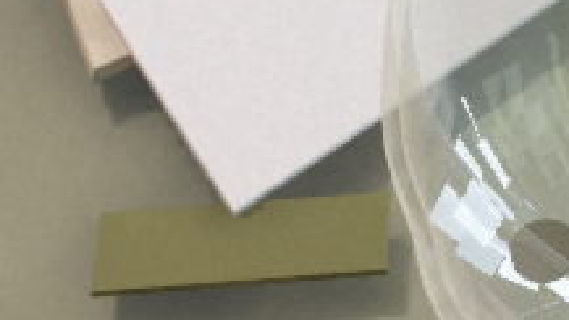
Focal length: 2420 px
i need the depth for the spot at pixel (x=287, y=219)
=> 0.40 m
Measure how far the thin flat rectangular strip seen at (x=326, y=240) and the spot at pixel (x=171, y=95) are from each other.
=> 0.04 m
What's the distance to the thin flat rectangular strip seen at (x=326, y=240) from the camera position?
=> 0.40 m
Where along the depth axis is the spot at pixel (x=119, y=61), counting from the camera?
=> 0.42 m
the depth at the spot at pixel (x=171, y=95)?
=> 0.41 m
